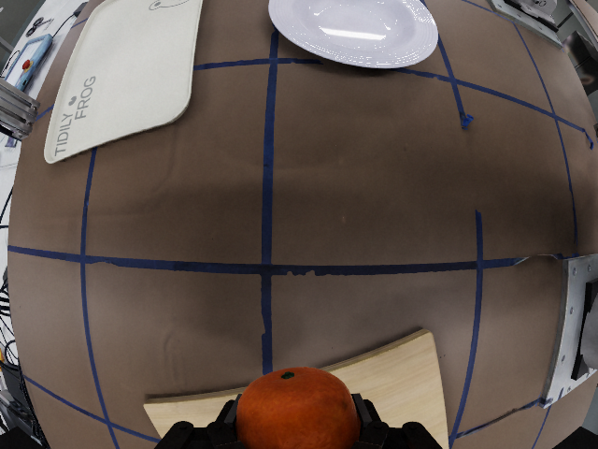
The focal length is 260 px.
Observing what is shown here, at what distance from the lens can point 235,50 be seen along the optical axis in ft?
0.890

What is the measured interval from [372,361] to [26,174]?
0.573 metres

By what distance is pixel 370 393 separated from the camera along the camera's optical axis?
0.214 metres

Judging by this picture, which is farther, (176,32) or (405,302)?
(176,32)

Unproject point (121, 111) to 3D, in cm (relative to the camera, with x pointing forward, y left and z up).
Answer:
(25.9, 22.9, 14.6)

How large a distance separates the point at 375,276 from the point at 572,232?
36.4 centimetres

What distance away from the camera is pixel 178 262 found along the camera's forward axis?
245mm

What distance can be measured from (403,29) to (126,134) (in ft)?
1.232

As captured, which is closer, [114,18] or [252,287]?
[252,287]

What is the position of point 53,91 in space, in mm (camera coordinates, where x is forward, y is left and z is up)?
(273, 445, 242)

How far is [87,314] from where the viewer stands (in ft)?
0.777

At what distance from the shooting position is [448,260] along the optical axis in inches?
9.65

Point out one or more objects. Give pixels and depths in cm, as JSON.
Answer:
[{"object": "cream tray", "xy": [151, 61], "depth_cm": 26.7}]

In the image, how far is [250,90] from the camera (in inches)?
10.40

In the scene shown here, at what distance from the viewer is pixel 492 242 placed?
247 millimetres

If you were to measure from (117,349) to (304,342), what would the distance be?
0.227 metres

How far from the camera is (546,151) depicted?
0.261 meters
